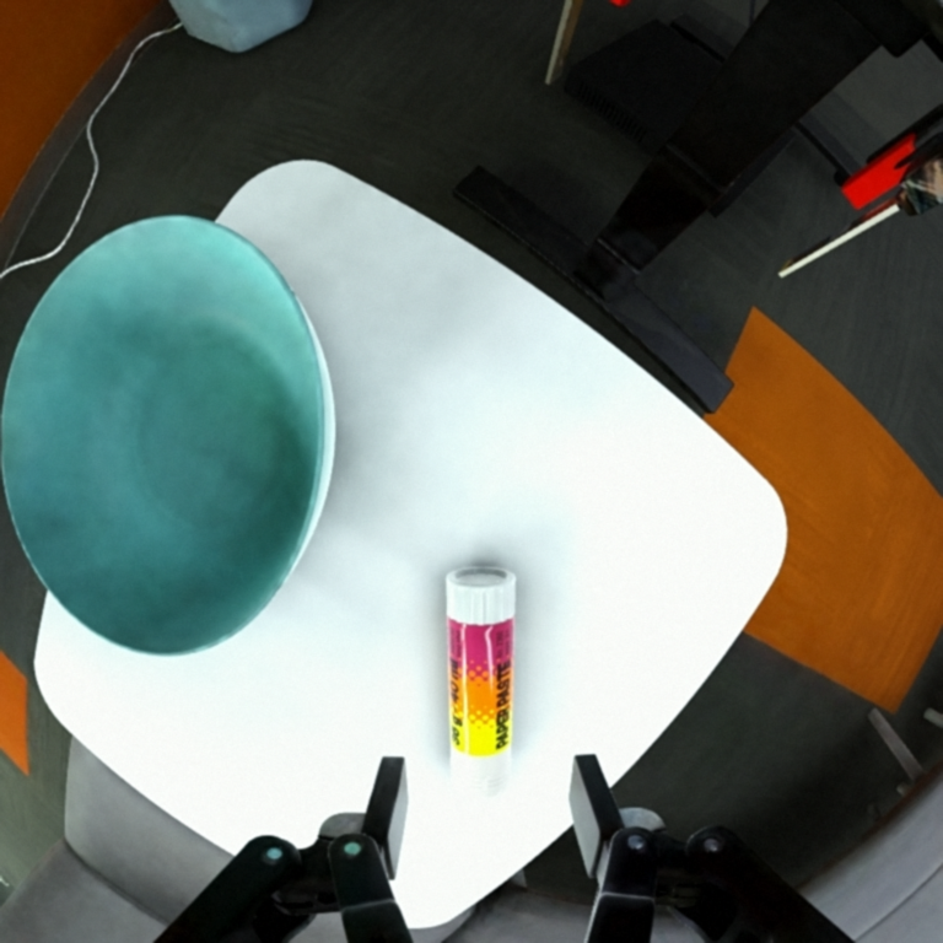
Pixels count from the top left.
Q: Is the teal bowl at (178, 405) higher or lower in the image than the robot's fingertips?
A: In the image, the teal bowl at (178, 405) appears higher than the robot's fingertips.
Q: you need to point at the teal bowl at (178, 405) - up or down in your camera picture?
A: Head up to aim at the teal bowl at (178, 405).
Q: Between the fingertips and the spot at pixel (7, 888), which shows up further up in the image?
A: In the image, the fingertips appear further up.
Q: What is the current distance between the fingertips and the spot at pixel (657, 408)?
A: I estimate 170 mm.
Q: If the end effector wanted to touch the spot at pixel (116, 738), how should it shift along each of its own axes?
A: 250 mm left, 90 mm down and 81 mm forward, gripper frame.
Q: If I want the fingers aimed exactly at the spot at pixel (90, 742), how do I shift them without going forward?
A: Shift it 283 mm left and 104 mm down.
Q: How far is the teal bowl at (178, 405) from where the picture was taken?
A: Roughly 200 mm from the viewpoint.
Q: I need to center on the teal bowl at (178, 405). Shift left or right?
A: I'm going with left.
